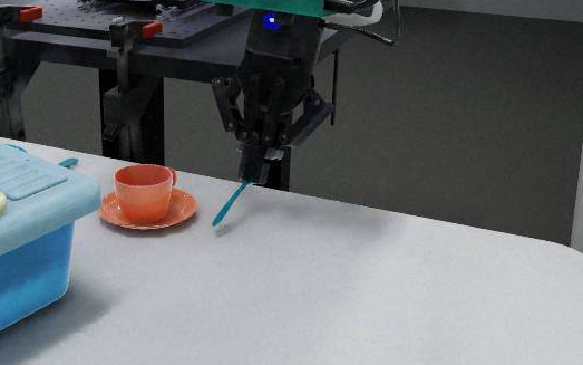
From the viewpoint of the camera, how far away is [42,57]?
0.986 m

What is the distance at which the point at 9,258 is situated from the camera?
57.3cm

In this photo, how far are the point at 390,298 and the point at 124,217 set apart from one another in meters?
0.275

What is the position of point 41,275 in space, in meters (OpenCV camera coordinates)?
(-0.193, 0.072, 0.611)

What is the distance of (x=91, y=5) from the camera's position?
1094 millimetres

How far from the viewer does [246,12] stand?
1.146 meters

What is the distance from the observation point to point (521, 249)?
0.767m

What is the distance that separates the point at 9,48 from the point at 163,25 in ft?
0.652

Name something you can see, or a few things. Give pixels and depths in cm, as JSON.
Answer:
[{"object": "orange mug", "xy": [146, 204], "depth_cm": 76.0}]

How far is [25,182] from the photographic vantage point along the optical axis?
60.8 cm

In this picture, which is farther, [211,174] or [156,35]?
[211,174]

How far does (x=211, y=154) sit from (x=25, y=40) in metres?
1.765

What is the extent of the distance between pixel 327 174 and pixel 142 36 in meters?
1.695

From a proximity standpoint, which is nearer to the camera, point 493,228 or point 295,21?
point 295,21

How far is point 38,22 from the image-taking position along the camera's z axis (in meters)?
1.021

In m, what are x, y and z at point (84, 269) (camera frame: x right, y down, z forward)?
(-0.181, 0.076, 0.693)

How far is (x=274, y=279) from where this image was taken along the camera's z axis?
694mm

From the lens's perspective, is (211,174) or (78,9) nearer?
(78,9)
